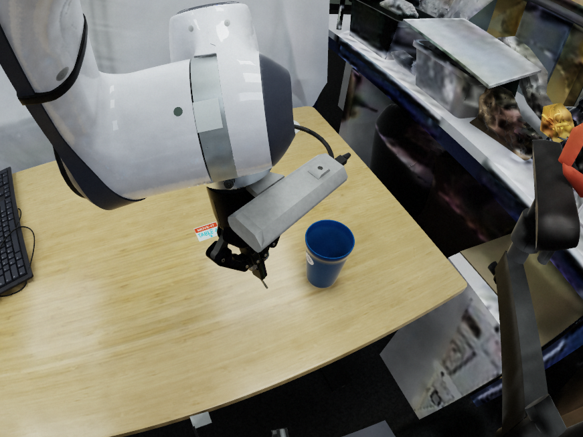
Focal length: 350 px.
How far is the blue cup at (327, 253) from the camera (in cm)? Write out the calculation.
Actual size ~ 7.6 cm
Opposite edges: (306, 253), (350, 253)
Apparent size = 350 - 306 = 44 px
Distance = focal length * actual size / apparent size = 350 * 7.6 / 44 = 60.5 cm
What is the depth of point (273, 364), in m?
0.525
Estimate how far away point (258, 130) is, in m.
0.217
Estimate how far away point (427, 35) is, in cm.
96.5
